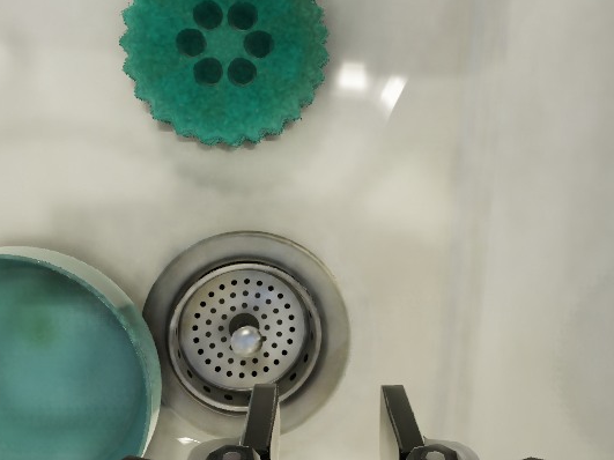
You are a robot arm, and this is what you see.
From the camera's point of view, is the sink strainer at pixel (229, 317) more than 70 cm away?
no
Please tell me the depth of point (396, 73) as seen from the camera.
35.1 cm
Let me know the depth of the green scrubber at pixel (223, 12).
30.7 cm
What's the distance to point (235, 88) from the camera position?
31.3 cm
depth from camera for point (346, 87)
35.1 cm
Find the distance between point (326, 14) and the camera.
34.6 cm
